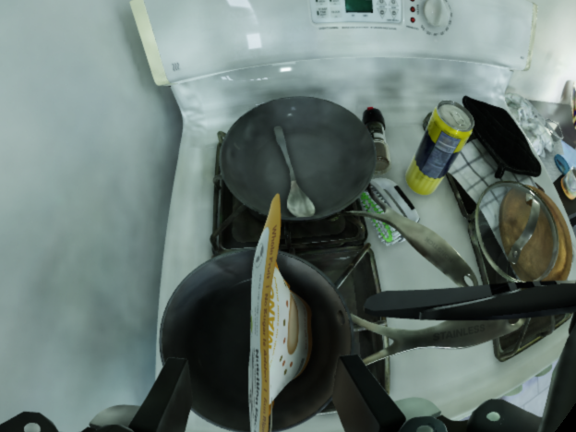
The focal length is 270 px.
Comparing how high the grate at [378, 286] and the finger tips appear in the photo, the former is higher.
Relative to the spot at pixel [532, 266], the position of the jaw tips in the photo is lower.
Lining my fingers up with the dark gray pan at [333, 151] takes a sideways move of 113 millimeters to the right.
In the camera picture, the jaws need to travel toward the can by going up.
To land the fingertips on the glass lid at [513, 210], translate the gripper 362 millimeters to the right, 44 millimeters up and 165 millimeters forward.
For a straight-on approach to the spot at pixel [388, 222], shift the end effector 134 millimeters to the right and 39 millimeters up.
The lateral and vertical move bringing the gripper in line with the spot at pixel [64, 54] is 213 millimeters to the left and 221 millimeters up.
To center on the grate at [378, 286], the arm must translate right.
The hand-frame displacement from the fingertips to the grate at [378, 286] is 154 millimeters to the right, 47 millimeters down and 219 millimeters forward.
